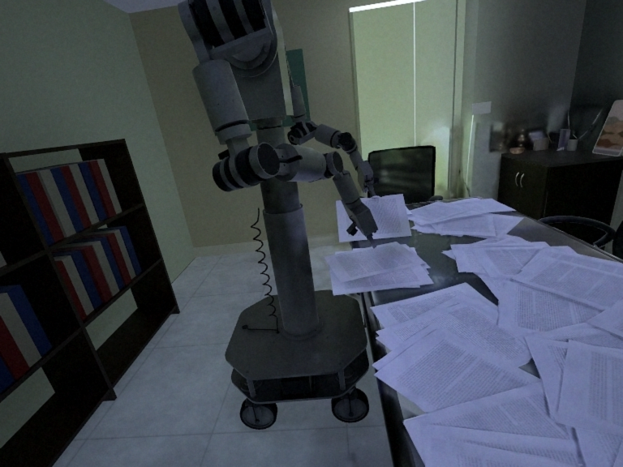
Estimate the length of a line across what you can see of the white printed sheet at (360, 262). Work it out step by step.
Real span ≈ 29.5 cm
Edge pixels: (331, 269), (410, 251)
Apparent span = √((410 − 331)² + (269 − 251)²) = 81 px
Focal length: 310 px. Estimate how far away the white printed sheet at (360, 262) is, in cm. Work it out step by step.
Distance from the camera = focal length × real span ÷ apparent span = 310 × 29.5 ÷ 81 = 112.9 cm
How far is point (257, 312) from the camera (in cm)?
154.1
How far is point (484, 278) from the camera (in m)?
0.898
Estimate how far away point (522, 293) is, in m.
0.819
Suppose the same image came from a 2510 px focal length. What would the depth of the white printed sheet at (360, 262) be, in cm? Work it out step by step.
Distance from the camera = focal length × real span ÷ apparent span = 2510 × 29.5 ÷ 81 = 914.1 cm
